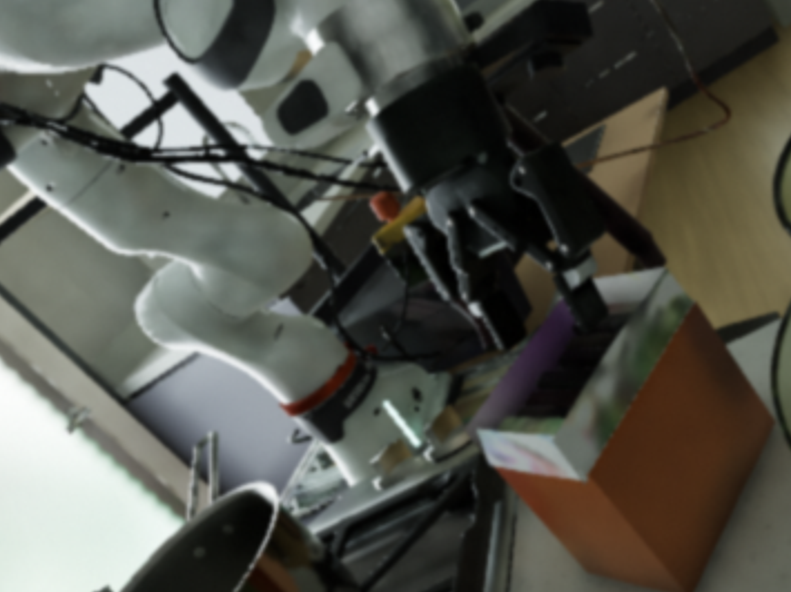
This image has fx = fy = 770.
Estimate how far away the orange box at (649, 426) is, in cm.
47.7
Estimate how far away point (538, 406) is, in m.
0.470
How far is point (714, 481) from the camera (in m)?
0.460
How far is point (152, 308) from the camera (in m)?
0.951
